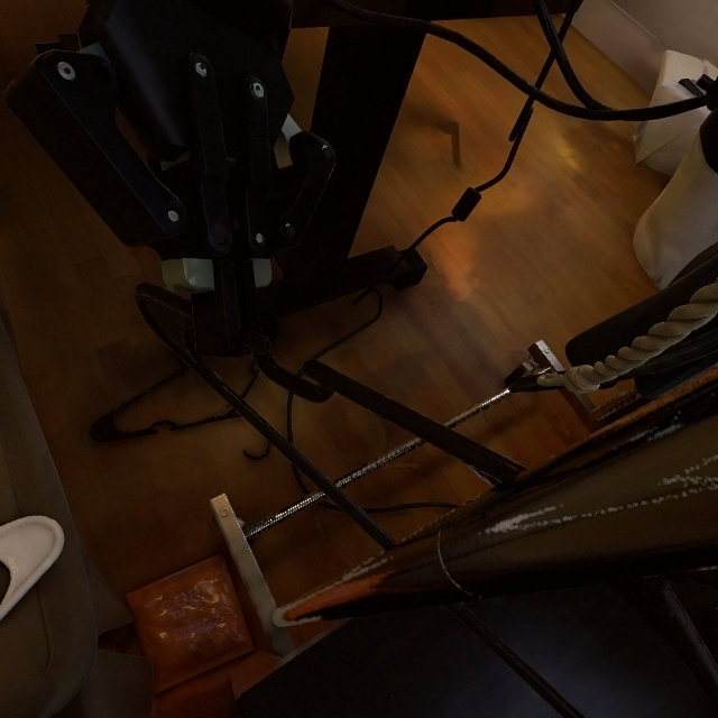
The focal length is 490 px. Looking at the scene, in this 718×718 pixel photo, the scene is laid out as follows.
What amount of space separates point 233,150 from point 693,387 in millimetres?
177

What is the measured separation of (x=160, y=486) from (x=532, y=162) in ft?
4.66

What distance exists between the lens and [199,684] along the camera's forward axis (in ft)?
2.30

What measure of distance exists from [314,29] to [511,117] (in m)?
0.72

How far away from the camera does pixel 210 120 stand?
172 mm

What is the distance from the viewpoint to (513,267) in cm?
128.8

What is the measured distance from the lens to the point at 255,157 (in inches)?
7.37

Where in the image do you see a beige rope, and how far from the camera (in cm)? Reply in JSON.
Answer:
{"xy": [679, 322], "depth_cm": 20.6}

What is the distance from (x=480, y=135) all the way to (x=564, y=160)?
0.30m

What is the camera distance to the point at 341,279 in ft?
3.27

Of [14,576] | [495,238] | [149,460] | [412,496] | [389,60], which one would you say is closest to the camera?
[14,576]

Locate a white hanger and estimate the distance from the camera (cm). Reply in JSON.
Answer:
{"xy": [26, 554], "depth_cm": 35.2}

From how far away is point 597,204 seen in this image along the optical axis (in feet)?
4.98

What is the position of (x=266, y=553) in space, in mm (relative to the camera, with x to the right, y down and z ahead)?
(-154, 323, 808)

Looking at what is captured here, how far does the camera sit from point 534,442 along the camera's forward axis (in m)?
1.04

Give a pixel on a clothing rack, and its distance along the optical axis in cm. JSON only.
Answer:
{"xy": [580, 505], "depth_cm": 7.5}

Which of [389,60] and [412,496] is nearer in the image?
[389,60]

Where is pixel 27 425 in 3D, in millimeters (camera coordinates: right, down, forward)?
(-307, 62, 450)

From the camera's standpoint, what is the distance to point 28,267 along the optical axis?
0.96 metres
